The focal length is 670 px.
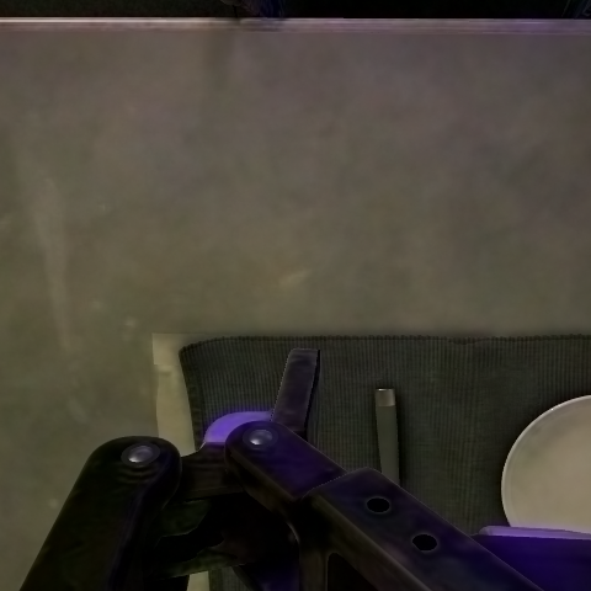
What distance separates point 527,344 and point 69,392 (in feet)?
1.137

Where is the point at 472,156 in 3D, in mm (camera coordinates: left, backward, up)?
(-118, -444, 92)

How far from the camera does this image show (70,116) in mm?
489

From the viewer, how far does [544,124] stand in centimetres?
43.2

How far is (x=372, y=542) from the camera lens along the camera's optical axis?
0.080m

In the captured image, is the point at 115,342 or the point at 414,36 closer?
the point at 414,36

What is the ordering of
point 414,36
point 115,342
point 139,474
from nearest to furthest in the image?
point 139,474 < point 414,36 < point 115,342

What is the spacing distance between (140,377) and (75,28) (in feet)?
0.811

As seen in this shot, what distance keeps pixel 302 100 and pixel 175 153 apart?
3.78 inches

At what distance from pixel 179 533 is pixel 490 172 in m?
0.387

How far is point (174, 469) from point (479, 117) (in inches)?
15.30

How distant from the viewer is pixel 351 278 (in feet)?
1.557

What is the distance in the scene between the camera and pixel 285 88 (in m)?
0.458

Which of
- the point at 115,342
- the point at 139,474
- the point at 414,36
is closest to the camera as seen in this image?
the point at 139,474

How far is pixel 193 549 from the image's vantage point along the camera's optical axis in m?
0.109

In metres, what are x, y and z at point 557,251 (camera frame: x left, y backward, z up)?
(-0.177, -0.445, 0.030)

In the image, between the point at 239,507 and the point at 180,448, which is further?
the point at 180,448

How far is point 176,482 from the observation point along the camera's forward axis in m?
0.106

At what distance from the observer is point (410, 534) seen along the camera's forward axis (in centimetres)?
8.1

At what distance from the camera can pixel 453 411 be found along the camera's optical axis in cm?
47.3

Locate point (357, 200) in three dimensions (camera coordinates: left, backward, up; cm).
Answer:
(-4.3, -46.3, 6.5)

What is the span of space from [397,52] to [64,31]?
22.5 centimetres
